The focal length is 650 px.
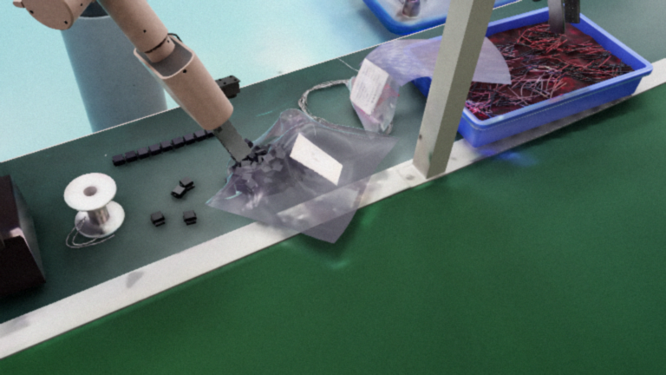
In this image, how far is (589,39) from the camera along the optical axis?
1.226m

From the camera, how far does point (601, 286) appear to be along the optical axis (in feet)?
2.954

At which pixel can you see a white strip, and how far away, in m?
(140, 285), 0.866 m

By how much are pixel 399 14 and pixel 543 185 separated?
4.976 ft

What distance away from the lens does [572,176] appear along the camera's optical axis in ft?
3.415

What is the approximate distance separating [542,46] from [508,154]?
26.3 centimetres

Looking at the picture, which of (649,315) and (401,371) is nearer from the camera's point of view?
(401,371)

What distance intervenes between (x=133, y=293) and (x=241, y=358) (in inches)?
6.86

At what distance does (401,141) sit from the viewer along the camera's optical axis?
3.549 ft

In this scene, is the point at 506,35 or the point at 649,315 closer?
the point at 649,315

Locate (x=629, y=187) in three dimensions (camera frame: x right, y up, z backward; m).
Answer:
(0.471, 0.001, -1.030)

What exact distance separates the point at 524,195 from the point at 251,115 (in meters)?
0.470

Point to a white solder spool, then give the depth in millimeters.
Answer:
(94, 196), 893 millimeters

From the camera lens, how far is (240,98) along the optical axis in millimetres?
1139

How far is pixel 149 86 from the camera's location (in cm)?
137.6

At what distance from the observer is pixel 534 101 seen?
1.092 meters

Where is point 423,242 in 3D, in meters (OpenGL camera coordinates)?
(0.131, -0.080, -0.938)

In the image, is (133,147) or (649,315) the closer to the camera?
(649,315)

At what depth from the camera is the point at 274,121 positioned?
1103 millimetres
